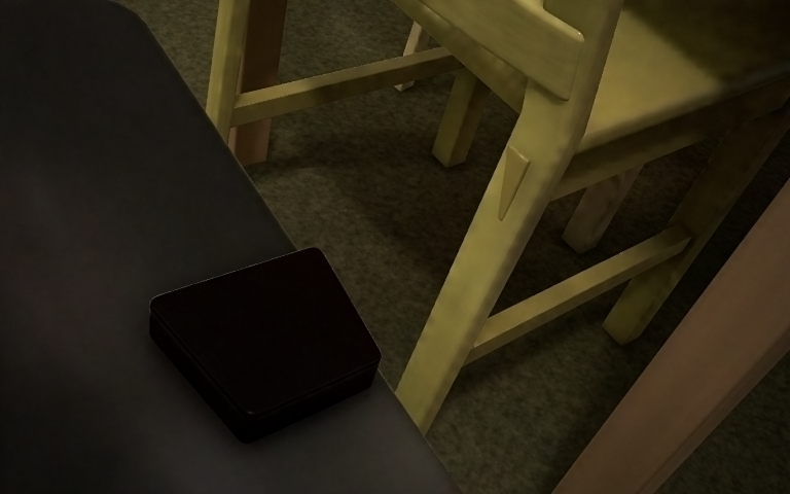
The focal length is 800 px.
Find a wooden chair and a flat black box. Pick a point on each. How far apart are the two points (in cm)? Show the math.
Wooden chair: pixel (572, 61), depth ≈ 44.7 cm
Flat black box: pixel (244, 325), depth ≈ 32.3 cm
Difference in the image plane ≈ 20.9 cm
Depth difference = 44.7 − 32.3 = 12.4 cm
Distance = √(difference in the image plane² + depth difference²) = √(20.9² + 12.4²) = 24.3 cm
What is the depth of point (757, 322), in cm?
47.1
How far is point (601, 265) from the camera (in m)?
0.802
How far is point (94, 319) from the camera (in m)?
0.336
